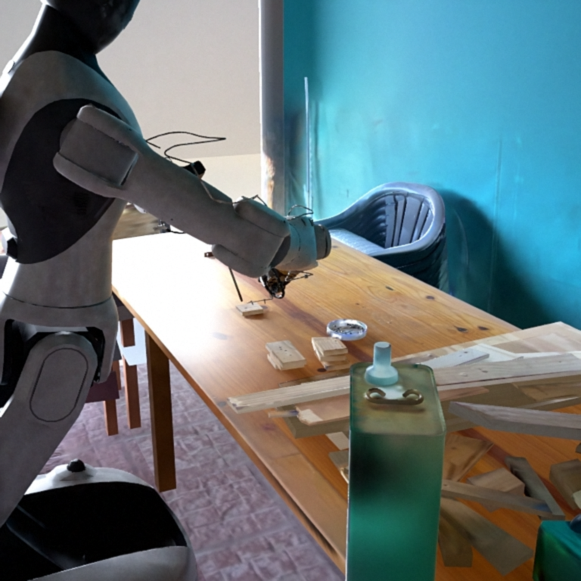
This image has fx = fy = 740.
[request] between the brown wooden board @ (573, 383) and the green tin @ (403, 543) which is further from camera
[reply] the brown wooden board
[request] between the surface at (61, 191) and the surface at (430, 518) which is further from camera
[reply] the surface at (61, 191)
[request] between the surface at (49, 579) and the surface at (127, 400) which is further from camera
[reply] the surface at (127, 400)
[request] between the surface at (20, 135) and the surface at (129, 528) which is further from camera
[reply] the surface at (129, 528)
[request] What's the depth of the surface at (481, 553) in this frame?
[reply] about 0.92 m
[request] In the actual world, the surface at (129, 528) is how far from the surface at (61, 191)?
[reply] about 0.96 m
